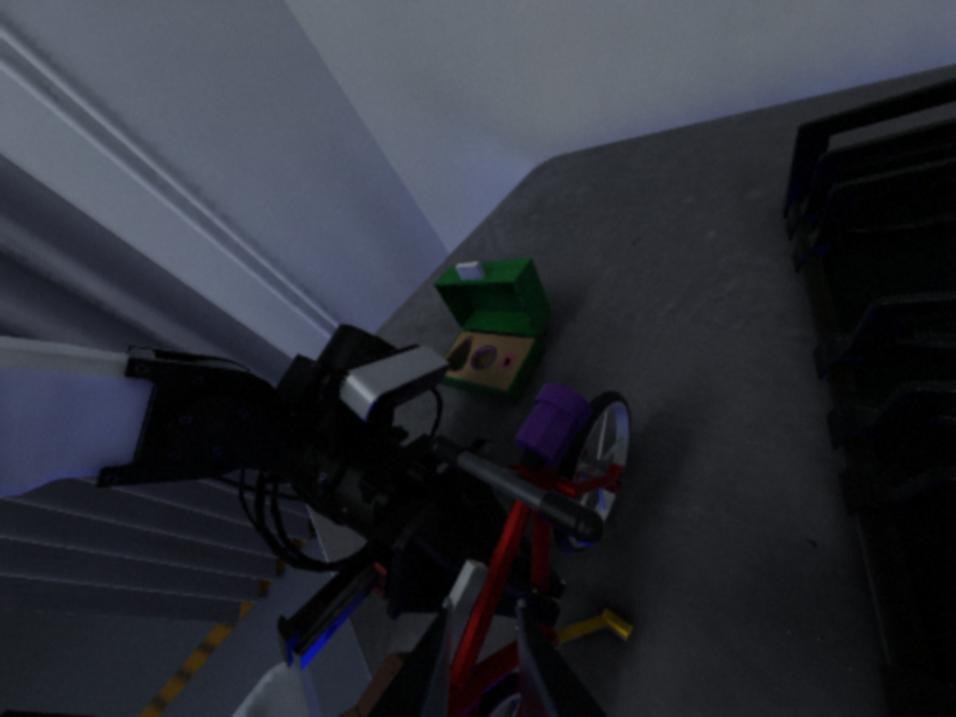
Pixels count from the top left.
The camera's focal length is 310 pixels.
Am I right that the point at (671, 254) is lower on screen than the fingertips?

Nope.

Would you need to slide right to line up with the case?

Yep.

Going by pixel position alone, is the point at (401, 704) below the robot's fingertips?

Yep.

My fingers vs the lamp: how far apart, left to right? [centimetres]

Right: 3.0 centimetres.

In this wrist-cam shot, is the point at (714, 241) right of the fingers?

Yep.

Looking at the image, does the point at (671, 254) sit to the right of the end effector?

Yep.

